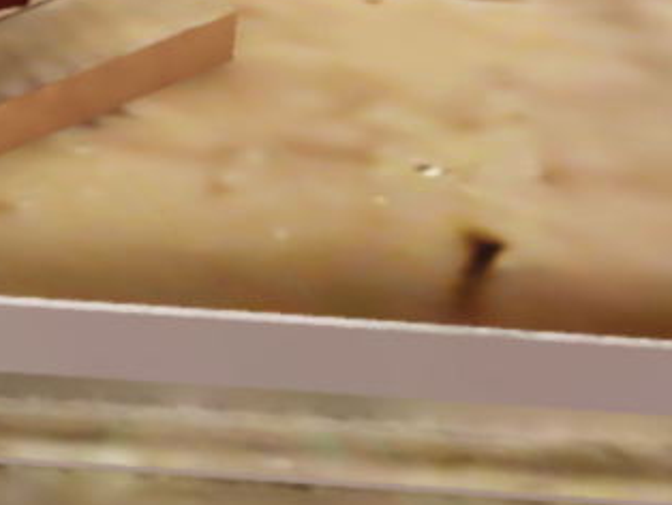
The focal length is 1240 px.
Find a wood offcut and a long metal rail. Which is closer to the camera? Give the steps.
Wood offcut: pixel (93, 24), depth ≈ 50.5 cm
Long metal rail: pixel (212, 369), depth ≈ 37.6 cm
Comparison: 37.6 < 50.5
Closer to the camera: long metal rail
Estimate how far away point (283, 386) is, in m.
0.378
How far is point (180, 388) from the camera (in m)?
0.379
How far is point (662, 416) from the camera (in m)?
0.374
